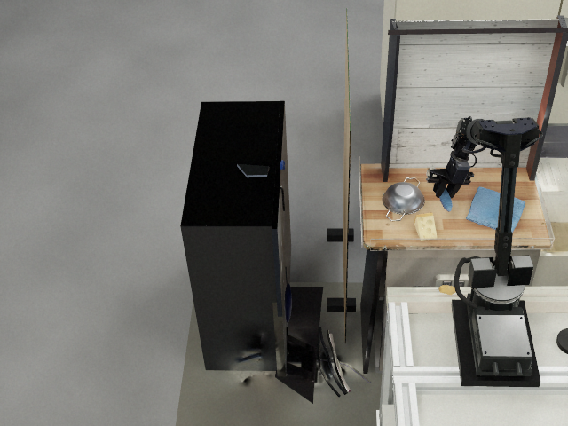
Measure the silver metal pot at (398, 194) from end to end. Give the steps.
Physical size ≈ 8.4 cm
Edges: (385, 207), (420, 191)
Apparent size = √((420 - 385)² + (207 - 191)²) = 38 px
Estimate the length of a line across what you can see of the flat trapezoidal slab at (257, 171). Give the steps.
Physical size ≈ 6.1 cm
Edges: (241, 170), (267, 172)
Apparent size = √((267 - 241)² + (172 - 170)²) = 26 px
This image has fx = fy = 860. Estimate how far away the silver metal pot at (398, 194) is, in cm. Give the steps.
Distance from the camera = focal length × physical size / apparent size = 860 × 8.4 / 38 = 190.1 cm
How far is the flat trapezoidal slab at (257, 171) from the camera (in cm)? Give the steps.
Distance from the camera = focal length × physical size / apparent size = 860 × 6.1 / 26 = 201.8 cm
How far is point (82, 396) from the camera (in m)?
2.17
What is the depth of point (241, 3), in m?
3.46
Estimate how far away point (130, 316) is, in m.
2.34
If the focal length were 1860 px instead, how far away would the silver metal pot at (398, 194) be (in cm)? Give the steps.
Distance from the camera = focal length × physical size / apparent size = 1860 × 8.4 / 38 = 411.2 cm
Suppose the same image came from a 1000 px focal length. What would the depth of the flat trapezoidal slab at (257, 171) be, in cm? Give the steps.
Distance from the camera = focal length × physical size / apparent size = 1000 × 6.1 / 26 = 234.6 cm
